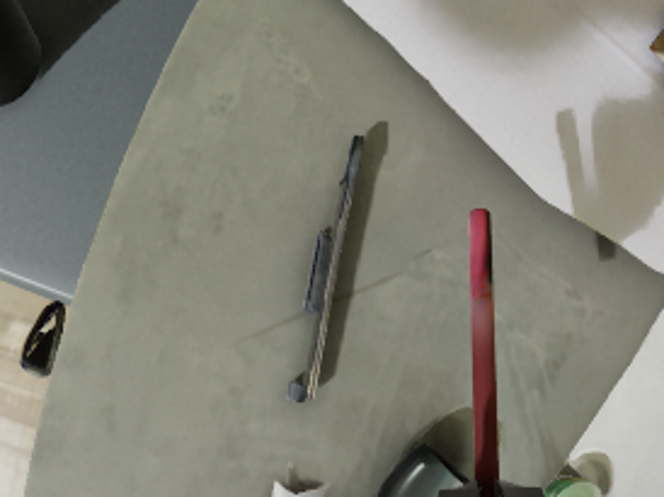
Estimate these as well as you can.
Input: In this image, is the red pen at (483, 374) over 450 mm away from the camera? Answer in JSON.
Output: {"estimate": false}
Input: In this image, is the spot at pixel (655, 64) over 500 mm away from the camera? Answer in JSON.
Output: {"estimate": false}
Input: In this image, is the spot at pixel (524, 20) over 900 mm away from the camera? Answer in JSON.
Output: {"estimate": false}
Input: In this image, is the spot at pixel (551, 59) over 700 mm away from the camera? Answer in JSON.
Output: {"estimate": false}
